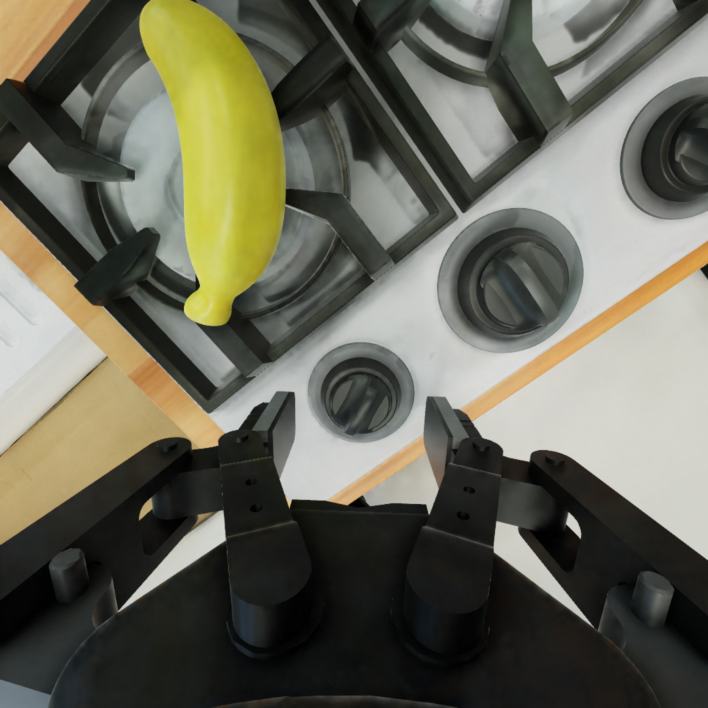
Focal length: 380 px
What's the camera depth reading for the yellow banana seen at <205, 88>?
[a] 18.9 centimeters [b] 9.9 centimeters
Answer:
b
delta depth the point at <95, 347> vs the stove knob seen at <355, 395>?
[a] 14.5 centimeters [b] 22.0 centimeters [c] 33.4 centimeters [d] 9.6 centimeters
Answer:
d
What distance separates the point at <79, 318> from the camera?
[a] 12.1 centimeters [b] 18.4 centimeters
Answer:
b
Which is further into the scene, the point at <589, 297> or the point at <692, 327>?
[a] the point at <692, 327> [b] the point at <589, 297>
Answer:
a
How far is the point at <399, 435> from me, looking through this camera?
[a] 18.1 centimeters [b] 10.0 centimeters
Answer:
a
Let me know the depth of the point at <17, 339>.
[a] 9.1 centimeters [b] 13.2 centimeters [c] 19.2 centimeters
Answer:
c
Compute the depth of the point at <373, 304> in camera coordinates.
[a] 7.5 centimeters [b] 16.4 centimeters [c] 5.1 centimeters [d] 11.1 centimeters
Answer:
b
